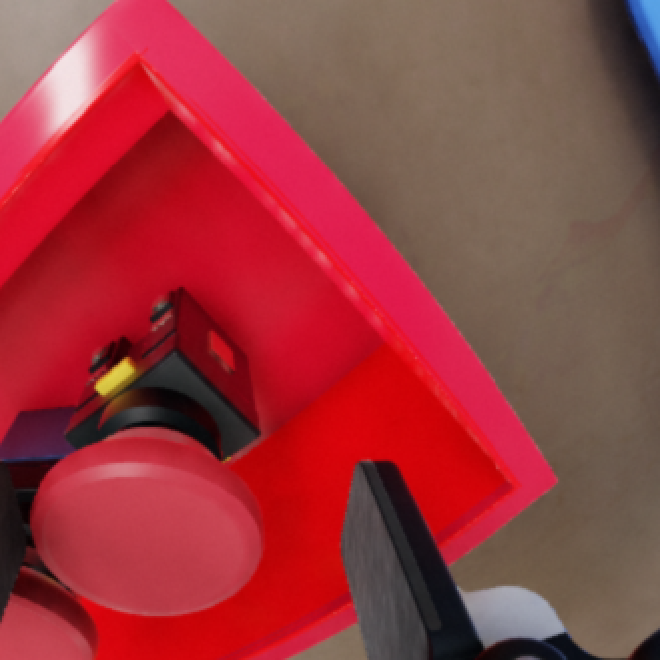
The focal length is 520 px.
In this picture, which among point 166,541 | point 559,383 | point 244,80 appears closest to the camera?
point 244,80

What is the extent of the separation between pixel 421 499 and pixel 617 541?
8.79 inches

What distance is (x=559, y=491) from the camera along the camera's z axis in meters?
0.216

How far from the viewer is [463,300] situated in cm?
16.4

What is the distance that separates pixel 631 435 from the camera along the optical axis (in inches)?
8.46

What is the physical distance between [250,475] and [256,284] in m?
0.058

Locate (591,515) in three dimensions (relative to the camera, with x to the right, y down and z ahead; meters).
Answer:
(0.136, 0.094, 0.231)

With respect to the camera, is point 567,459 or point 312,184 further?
point 567,459

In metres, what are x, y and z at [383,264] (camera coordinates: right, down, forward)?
(0.007, -0.009, 0.069)

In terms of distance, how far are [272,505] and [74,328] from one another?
0.245 ft

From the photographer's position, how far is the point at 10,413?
140mm

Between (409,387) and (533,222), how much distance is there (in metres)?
0.072

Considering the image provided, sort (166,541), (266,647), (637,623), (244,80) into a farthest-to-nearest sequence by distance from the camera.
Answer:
1. (637,623)
2. (266,647)
3. (166,541)
4. (244,80)

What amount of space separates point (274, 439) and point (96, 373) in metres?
0.060

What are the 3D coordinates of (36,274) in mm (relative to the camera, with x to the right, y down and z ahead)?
(-80, -15, 125)

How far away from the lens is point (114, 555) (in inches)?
2.97

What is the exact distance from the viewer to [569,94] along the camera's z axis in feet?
0.481

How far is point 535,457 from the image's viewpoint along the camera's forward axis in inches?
3.56

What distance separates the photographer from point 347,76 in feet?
0.428

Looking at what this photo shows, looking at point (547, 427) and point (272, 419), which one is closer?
point (272, 419)

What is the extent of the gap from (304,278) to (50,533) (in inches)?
3.72

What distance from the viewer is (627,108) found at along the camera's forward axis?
15.3cm

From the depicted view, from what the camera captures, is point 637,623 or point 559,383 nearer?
point 559,383
